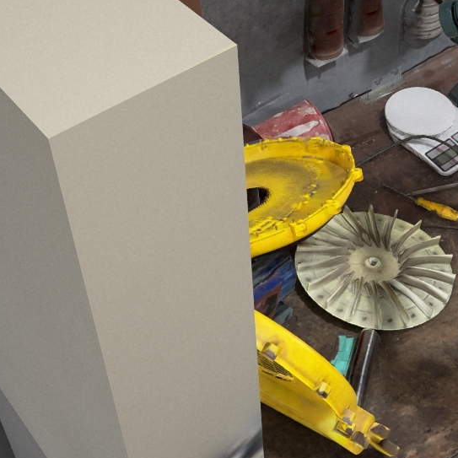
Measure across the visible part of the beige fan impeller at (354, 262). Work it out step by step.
True size ≈ 26.7 cm
Edge pixels: (296, 251), (452, 282)
Apparent size = √((452 - 296)² + (282 - 251)²) = 159 px
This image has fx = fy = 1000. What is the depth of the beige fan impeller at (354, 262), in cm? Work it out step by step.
Depth = focal length × true size / apparent size = 1000 × 26.7 / 159 = 167.9 cm
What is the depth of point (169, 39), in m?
0.736
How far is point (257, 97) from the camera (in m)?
1.854
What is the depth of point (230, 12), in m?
1.688
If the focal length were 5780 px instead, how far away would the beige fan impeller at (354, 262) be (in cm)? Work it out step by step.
Depth = focal length × true size / apparent size = 5780 × 26.7 / 159 = 970.6 cm
